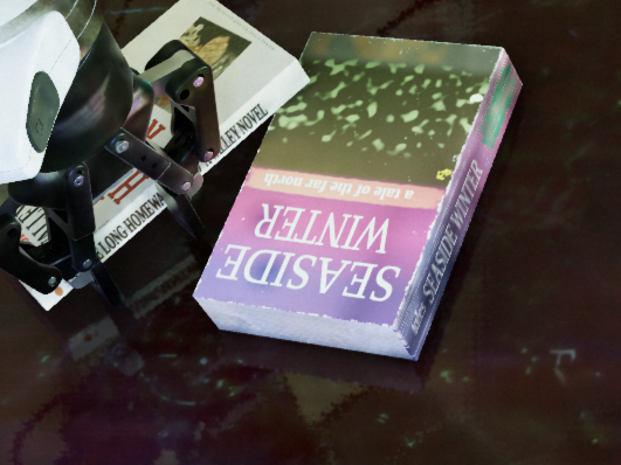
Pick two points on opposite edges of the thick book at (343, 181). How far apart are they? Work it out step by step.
Actual size: about 11.4 cm
Edges: (258, 149), (467, 229)
Size in the image = sqrt((467 - 258)^2 + (229 - 149)^2) = 224 px
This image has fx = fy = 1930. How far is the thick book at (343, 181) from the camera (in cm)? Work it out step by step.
Distance from the camera = focal length * actual size / size in the image = 1930 * 11.4 / 224 = 98.2 cm
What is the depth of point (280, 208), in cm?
94.4
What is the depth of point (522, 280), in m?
0.912
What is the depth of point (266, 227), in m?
0.939
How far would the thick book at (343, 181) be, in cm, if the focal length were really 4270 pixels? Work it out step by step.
Distance from the camera = focal length * actual size / size in the image = 4270 * 11.4 / 224 = 217.3 cm
